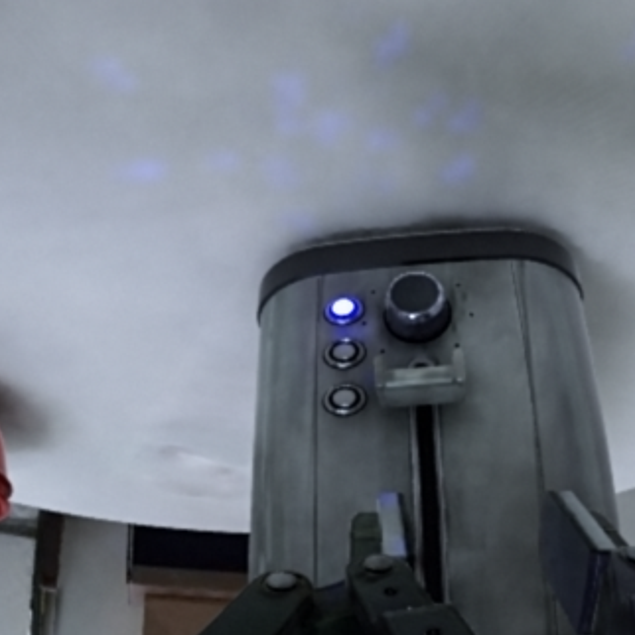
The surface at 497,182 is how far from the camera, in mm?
About 255 millimetres
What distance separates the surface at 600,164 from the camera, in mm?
About 241 millimetres
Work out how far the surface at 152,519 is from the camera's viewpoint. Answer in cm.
About 67.7 centimetres
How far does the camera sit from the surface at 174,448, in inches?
About 19.6 inches
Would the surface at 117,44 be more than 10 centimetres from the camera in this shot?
Yes
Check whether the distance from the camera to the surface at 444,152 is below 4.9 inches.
No
